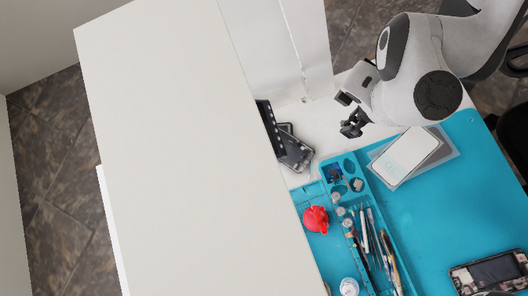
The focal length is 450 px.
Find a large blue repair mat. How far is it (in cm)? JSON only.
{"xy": [478, 196], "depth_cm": 93.2}
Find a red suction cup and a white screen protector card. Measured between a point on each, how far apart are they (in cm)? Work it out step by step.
Red suction cup: pixel (314, 223), depth ~ 99.0 cm
White screen protector card: pixel (397, 164), depth ~ 98.8 cm
Difference in the image plane ~ 22.5 cm
Depth difference = 99.0 - 98.8 = 0.2 cm
Total distance = sqrt(difference in the image plane**2 + depth difference**2) = sqrt(22.5**2 + 0.2**2) = 22.5 cm
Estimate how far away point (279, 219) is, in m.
0.450
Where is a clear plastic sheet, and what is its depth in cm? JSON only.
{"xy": [443, 152], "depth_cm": 96.9}
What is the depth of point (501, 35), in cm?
64.5
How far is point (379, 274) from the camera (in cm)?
94.6
